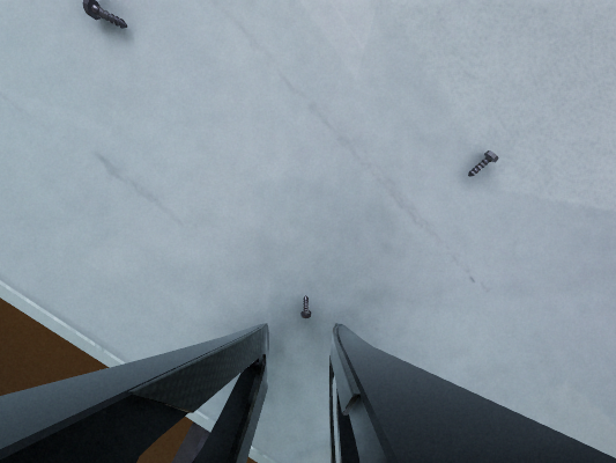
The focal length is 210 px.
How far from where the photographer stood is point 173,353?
0.157ft

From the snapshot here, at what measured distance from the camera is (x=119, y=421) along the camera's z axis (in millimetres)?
29

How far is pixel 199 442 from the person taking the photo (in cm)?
20.2

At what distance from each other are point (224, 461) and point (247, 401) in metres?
0.014

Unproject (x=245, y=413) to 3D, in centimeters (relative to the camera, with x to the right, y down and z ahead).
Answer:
(-1.7, 6.0, 6.3)

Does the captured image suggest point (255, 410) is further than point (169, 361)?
Yes

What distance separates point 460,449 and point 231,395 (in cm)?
7.3

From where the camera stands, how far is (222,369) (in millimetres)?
50

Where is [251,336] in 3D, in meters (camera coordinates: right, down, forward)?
(-0.016, 0.037, 0.066)

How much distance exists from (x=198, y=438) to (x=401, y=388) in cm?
29.1

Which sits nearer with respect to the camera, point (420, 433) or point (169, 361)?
point (420, 433)

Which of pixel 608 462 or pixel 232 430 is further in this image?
pixel 232 430

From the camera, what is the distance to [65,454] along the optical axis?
24 millimetres

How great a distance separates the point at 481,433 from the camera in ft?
0.057

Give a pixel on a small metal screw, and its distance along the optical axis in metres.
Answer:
[95,8], 0.070 metres

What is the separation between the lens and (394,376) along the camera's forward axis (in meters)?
0.031

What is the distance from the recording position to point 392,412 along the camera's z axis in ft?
0.071

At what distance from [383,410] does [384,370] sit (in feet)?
0.043
